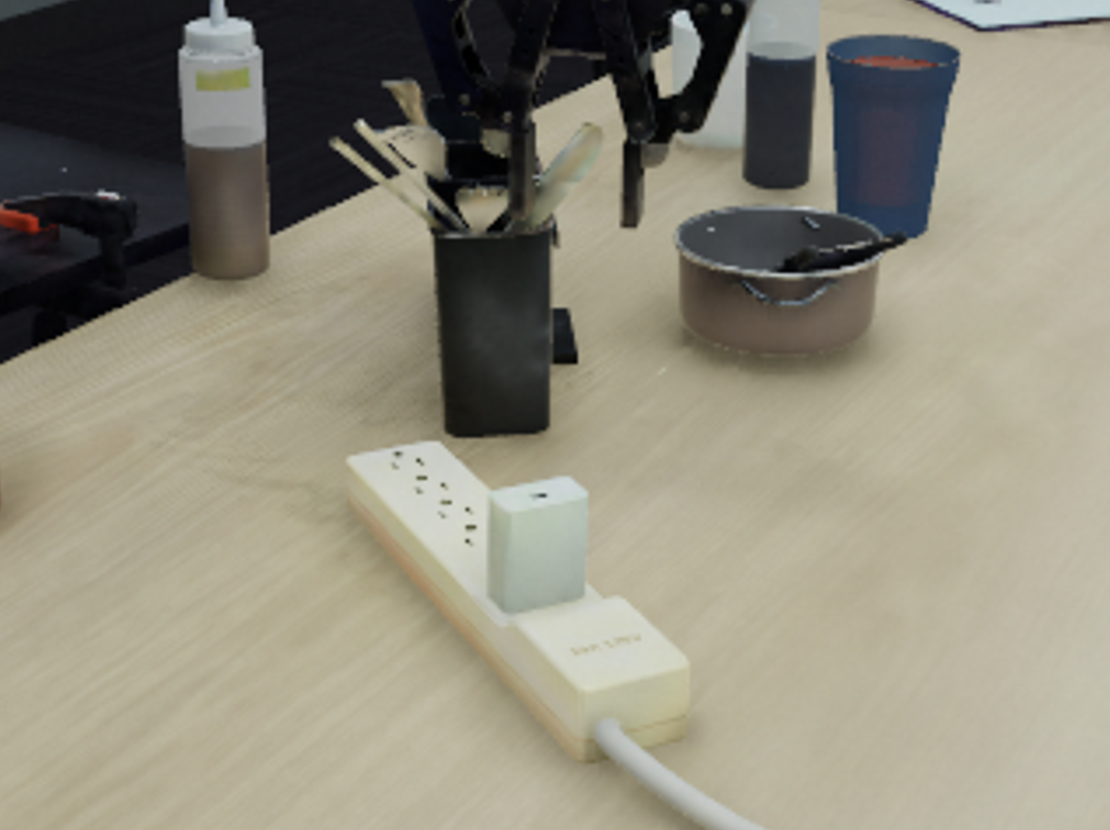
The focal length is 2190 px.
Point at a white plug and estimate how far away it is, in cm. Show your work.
Pixel: (530, 565)
Endpoints: (537, 484), (537, 609)
Size in pixels = 609 - 484 = 125 px
Actual size ≈ 5.2 cm
Distance from the camera = focal length · actual size / size in pixels = 2190 · 5.2 / 125 = 91.1 cm
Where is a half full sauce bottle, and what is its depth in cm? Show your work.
Pixel: (218, 253)
Endpoints: (219, 53), (231, 279)
Size in pixels = √((231 - 219)² + (279 - 53)²) = 226 px
Actual size ≈ 13.9 cm
Distance from the camera = focal length · actual size / size in pixels = 2190 · 13.9 / 226 = 134.7 cm
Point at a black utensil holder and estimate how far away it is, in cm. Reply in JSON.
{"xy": [474, 320], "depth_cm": 109.7}
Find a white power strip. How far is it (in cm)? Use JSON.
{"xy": [618, 667], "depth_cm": 84.3}
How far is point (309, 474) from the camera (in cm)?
108.0
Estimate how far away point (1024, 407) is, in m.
1.173
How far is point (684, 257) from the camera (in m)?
1.237
